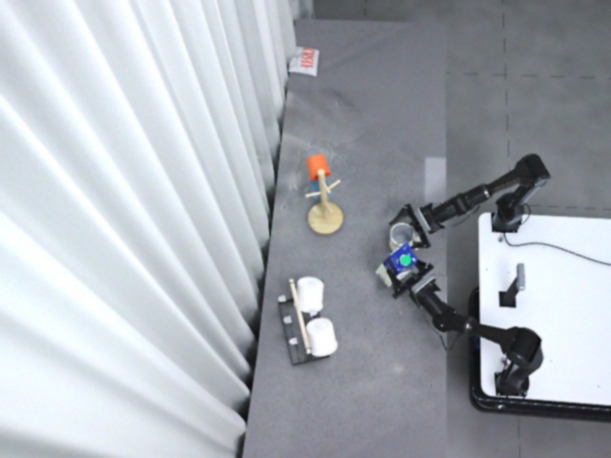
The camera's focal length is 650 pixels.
The camera is separated from the white cup near 325,345 by 7 ft.
In the real scene, the flat white packet near 304,57 and the black wire cup rack near 293,290 are separated by 4 ft, point to point.
Between the wooden mug tree near 319,218 and the blue white milk carton near 398,260, the lens is nearest to the blue white milk carton.
